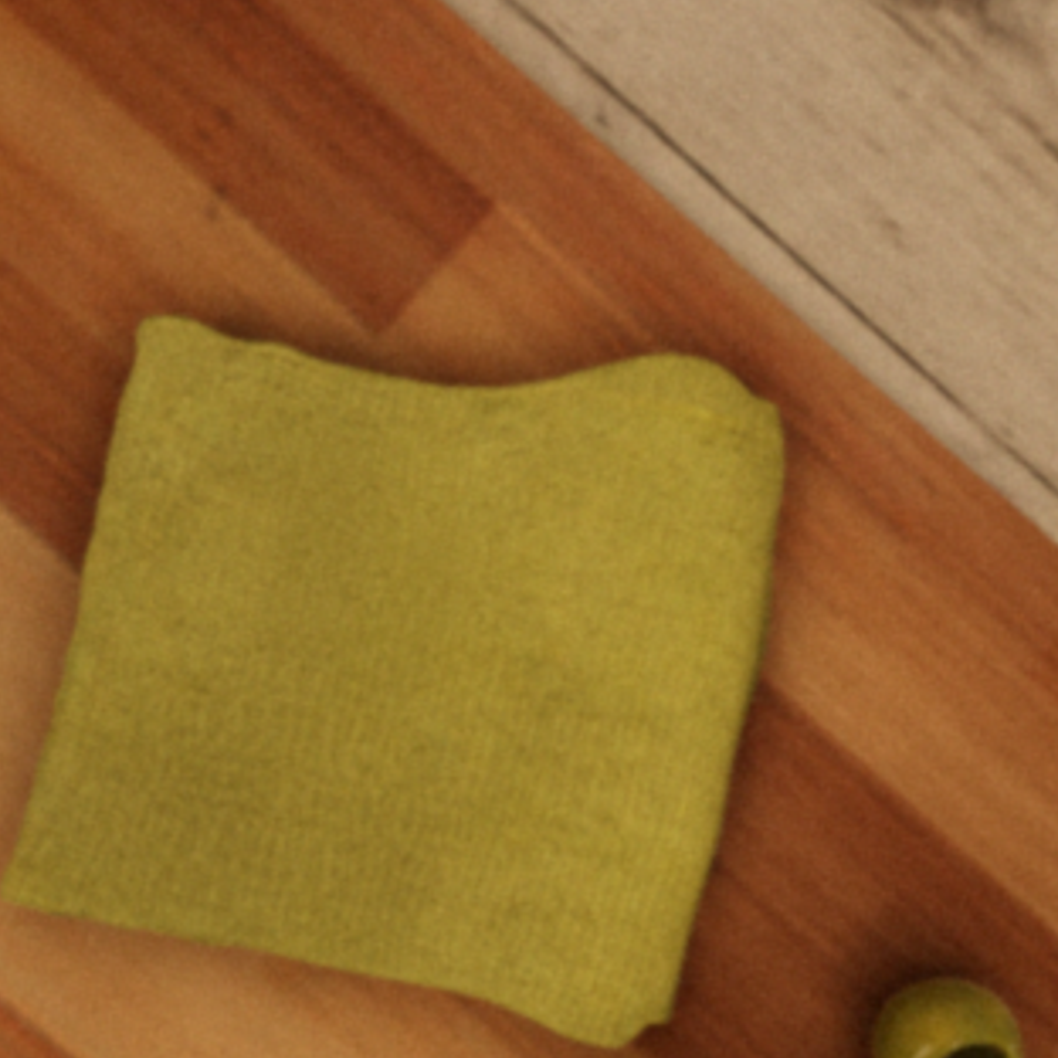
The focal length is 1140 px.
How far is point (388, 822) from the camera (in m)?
0.173
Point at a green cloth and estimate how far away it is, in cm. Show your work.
Pixel: (293, 608)
Edge pixels: (85, 566), (742, 724)
Size in the image = √((742 − 85)² + (724 − 566)²) = 676 px
Physical size ≈ 10.3 cm
Distance from the camera = focal length × physical size / size in the image = 1140 × 10.3 / 676 = 17.4 cm
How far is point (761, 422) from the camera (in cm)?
17.5
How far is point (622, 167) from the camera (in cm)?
18.6
